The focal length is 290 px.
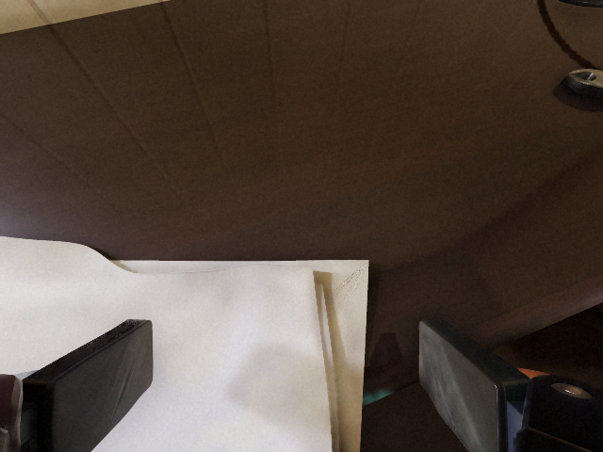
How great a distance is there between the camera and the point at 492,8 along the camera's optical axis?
20.2 centimetres

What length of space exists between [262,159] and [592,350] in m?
0.452

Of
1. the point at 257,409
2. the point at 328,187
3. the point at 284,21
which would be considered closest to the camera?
the point at 257,409

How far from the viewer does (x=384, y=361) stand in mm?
111

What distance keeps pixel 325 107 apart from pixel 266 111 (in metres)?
0.033

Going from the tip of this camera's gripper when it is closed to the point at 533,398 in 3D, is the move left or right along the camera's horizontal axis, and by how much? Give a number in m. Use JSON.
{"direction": "right", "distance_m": 0.041}

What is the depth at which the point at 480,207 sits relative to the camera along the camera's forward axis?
0.452 feet

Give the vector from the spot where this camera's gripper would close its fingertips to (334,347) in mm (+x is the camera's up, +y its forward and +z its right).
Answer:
(-7, 5, 17)

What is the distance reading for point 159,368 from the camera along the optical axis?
0.351ft

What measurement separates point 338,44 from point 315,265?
0.486ft

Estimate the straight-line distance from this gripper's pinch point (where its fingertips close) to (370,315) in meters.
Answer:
0.035

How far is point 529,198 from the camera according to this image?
0.140 meters

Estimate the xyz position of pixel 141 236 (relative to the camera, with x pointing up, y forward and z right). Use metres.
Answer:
(-0.005, 0.132, -0.072)

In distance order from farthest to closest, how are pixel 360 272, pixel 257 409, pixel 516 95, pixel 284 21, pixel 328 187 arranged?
pixel 284 21
pixel 516 95
pixel 328 187
pixel 360 272
pixel 257 409

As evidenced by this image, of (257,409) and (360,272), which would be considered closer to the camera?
(257,409)

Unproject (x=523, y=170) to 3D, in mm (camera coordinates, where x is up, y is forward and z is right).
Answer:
(28, 146, 112)

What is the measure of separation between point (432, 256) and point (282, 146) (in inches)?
3.59

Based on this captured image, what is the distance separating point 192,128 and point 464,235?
147 mm

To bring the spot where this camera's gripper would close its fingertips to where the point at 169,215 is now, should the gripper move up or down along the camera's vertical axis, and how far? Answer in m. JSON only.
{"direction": "up", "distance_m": 0.045}

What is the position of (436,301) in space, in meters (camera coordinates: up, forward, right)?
(-0.031, 0.120, 0.056)

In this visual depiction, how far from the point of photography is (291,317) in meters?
0.113

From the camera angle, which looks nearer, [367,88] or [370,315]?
[370,315]

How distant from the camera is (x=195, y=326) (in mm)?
112

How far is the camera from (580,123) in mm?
159

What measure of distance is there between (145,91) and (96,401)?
16.3 centimetres

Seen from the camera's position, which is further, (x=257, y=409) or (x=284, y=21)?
(x=284, y=21)

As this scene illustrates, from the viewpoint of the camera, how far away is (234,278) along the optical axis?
0.388 feet
